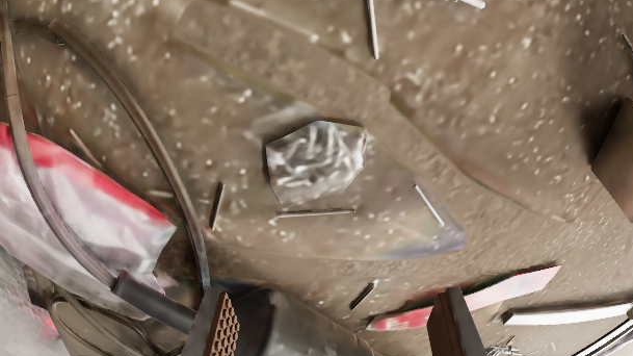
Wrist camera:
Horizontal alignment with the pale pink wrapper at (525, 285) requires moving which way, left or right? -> right
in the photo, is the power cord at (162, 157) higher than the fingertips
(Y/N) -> Y
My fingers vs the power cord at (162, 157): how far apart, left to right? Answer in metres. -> 0.074m to the left
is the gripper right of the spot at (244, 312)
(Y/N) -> Y
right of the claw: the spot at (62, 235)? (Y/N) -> N
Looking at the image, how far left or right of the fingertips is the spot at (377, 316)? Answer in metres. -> 0.030m to the right
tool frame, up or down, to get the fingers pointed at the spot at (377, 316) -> down
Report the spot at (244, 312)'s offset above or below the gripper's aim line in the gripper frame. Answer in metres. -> 0.077m down
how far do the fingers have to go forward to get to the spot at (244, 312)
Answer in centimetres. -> 4.0cm
